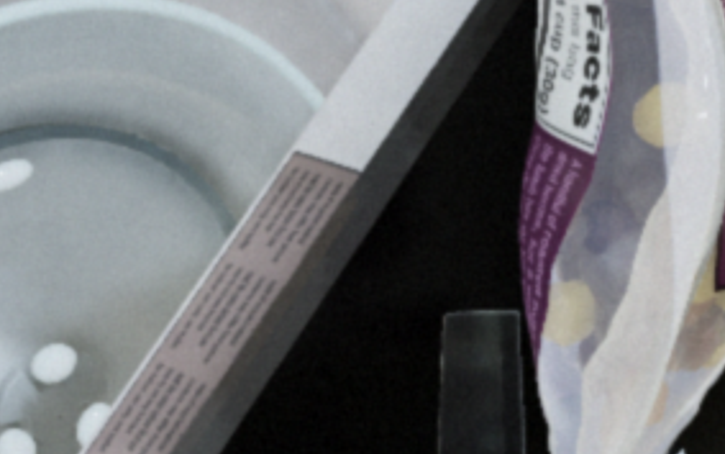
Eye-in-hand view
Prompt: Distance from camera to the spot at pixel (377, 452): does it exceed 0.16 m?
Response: Yes

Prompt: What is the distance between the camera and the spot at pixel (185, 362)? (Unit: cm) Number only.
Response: 28.3

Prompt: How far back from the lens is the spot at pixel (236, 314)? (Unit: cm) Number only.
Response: 28.3

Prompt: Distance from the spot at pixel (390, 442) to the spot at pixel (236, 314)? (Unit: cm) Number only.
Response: 3.3

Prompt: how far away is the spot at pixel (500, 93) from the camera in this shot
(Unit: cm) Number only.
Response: 28.5

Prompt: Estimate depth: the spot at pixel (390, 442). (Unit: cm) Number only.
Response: 28.7

